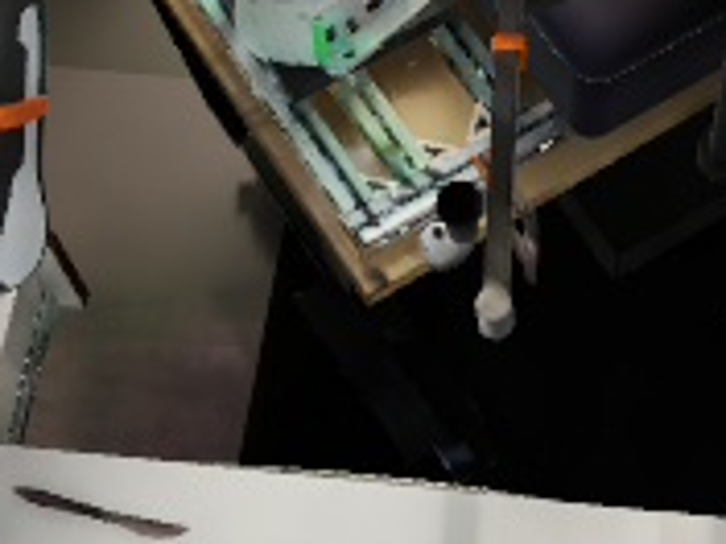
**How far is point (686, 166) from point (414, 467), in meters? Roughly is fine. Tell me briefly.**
Measured in 3D, the distance from point (686, 166) to point (414, 467) is 0.6 meters.

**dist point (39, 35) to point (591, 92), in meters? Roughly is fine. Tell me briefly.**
Straight-line distance, point (39, 35) to point (591, 92): 0.6 meters.

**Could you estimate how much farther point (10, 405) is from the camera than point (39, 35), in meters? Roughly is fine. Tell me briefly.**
In this image, point (10, 405) is behind point (39, 35) by roughly 0.5 meters.

